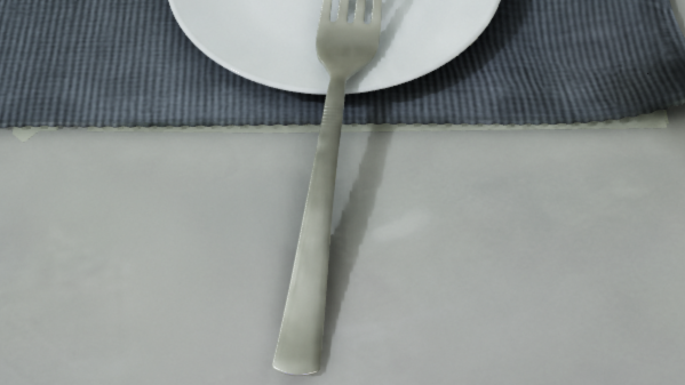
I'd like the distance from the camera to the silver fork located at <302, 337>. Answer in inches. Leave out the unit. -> 18.8
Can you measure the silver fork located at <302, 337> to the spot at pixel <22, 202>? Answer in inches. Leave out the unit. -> 4.9
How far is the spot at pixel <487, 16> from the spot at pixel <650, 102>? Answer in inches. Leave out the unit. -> 2.9
